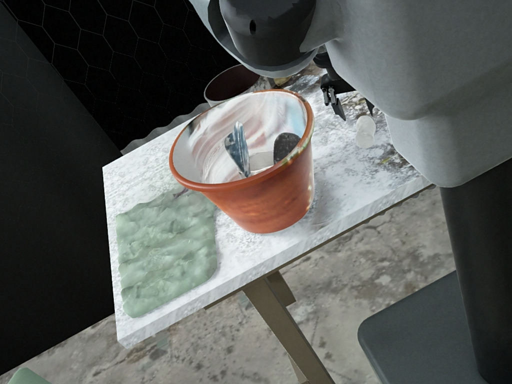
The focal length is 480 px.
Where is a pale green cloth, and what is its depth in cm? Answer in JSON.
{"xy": [181, 229], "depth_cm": 103.6}
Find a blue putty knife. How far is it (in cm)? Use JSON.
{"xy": [240, 158], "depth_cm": 97.3}
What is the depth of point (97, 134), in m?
1.71
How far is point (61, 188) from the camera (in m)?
1.78
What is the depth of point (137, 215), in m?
1.12
